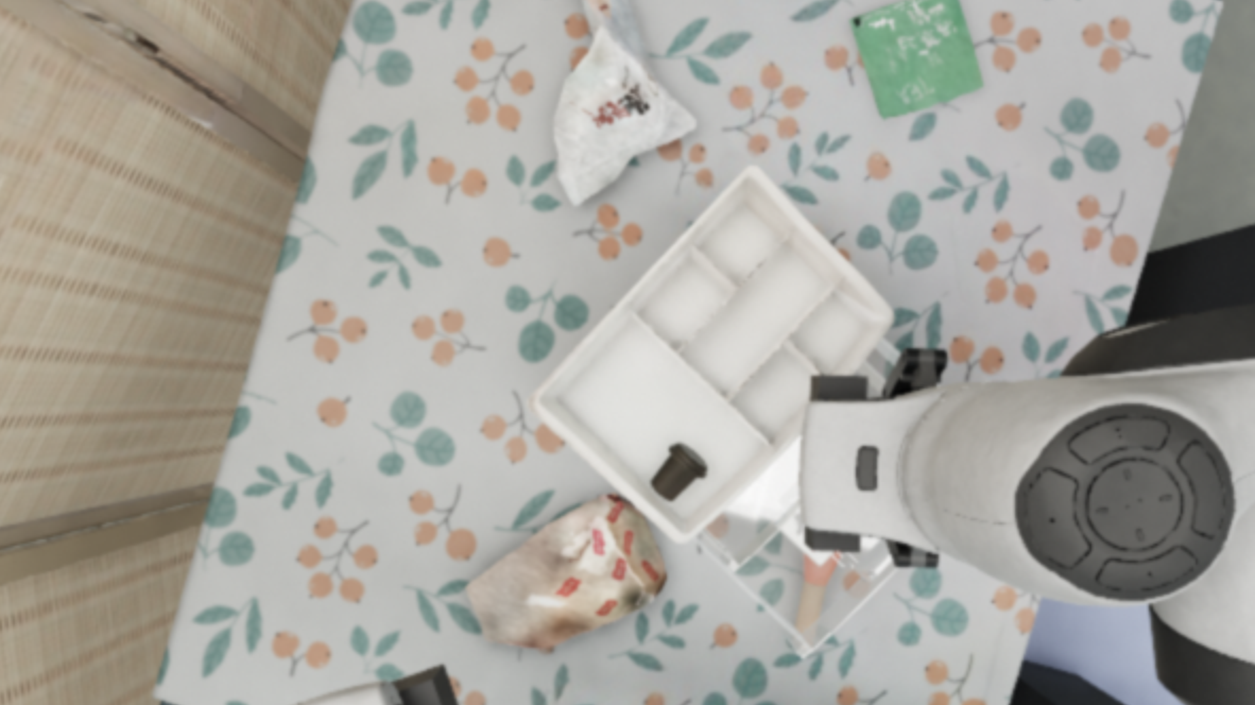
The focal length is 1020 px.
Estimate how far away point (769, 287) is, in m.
0.688
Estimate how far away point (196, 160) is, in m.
0.914
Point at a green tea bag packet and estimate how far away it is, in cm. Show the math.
Position in the image: (899, 54)
Endpoints: (866, 70), (970, 36)
Apparent size = √((970 − 866)² + (70 − 36)²) = 109 px
Real size ≈ 9.6 cm
Depth = focal length × real size ÷ apparent size = 1020 × 9.6 ÷ 109 = 89.8 cm
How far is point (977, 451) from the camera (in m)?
0.387
